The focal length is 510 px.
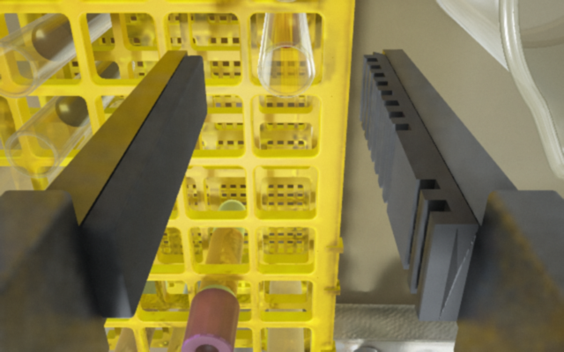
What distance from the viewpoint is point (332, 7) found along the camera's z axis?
11.8 centimetres

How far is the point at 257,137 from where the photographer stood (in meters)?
0.167

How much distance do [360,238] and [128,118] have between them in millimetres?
176

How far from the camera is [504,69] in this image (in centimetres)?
19.1

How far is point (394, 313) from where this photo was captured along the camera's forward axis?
243 mm

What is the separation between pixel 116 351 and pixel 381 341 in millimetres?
114

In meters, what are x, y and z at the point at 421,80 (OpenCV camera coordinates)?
(0.021, -0.015, 0.078)

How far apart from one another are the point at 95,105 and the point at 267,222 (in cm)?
5.6

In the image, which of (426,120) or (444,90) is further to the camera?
(444,90)

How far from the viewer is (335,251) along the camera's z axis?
15.2 centimetres

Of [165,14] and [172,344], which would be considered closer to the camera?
[165,14]

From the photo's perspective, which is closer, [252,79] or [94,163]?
[94,163]

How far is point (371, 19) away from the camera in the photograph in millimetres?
182

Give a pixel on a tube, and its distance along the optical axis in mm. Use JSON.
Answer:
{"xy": [285, 50], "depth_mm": 141}

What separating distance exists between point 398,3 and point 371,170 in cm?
6.7

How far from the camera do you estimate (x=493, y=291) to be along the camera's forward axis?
0.042 m

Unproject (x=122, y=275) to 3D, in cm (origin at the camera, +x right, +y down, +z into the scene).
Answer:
(-1.5, 0.9, 4.9)

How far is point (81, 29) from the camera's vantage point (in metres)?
0.120
